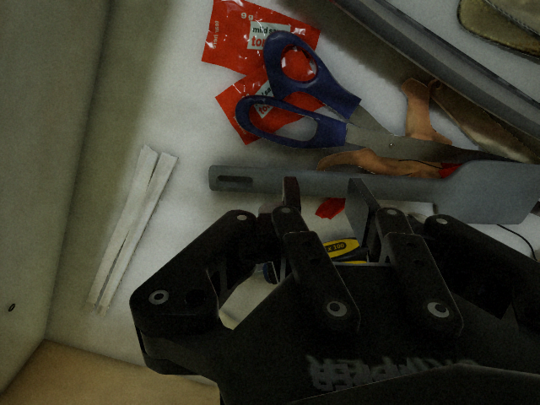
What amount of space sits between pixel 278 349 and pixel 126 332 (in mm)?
326

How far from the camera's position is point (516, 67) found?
19.2 cm

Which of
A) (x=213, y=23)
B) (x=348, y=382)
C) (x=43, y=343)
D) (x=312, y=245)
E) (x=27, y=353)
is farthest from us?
(x=43, y=343)

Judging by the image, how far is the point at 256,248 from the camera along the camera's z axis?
0.401 ft

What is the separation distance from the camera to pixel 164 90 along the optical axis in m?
0.208

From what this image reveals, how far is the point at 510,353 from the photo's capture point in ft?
0.234

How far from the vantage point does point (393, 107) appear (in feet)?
0.696

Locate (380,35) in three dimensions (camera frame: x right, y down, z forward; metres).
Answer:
(0.054, -0.082, 0.147)

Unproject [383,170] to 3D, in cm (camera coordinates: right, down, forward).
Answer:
(8.6, -2.5, 22.7)

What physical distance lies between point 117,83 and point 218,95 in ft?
0.229

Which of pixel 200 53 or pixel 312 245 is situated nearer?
pixel 312 245

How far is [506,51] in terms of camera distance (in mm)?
188

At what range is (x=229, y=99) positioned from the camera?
8.16 inches

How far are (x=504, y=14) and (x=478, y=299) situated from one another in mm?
170

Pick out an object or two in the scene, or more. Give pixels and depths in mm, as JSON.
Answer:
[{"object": "off-white strip", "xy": [140, 176], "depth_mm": 236}, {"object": "white strip", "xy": [121, 261], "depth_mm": 279}, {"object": "blue handled scissors", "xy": [337, 137], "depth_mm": 208}]

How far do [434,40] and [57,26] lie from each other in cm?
20.9

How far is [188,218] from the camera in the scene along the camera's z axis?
259mm
